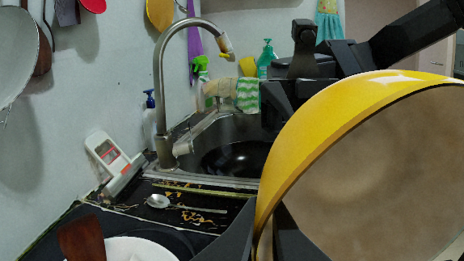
Input: Is the skimmer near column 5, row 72 to the gripper's left or to its right? Reply in plain English.
Output: Left, as far as I can tell.
Input: how far is the steel tap near column 164, row 144 in front of gripper along the direction its pointing
Reply in plain English.
Output: 33.0cm forward.
Input: What is the two-direction offset between the gripper axis and the brown wooden spatula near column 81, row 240? Reply in plain English.
Output: Move 24.4cm to the left and 15.4cm down.
Input: Whether the steel tap near column 164, row 144 is to the gripper's right.
Output: No.
Input: How much higher or lower than the tool line is the skimmer, as seen by the wrist camera? Reply in plain English.
Output: Move 7.8cm up.
Input: I need the approach-axis distance from the fingertips to the skimmer. Reply in plain English.
Output: Close to 10.8cm.
Input: would 3cm of forward travel leave the gripper short of the brown wooden spatula
Output: Yes.
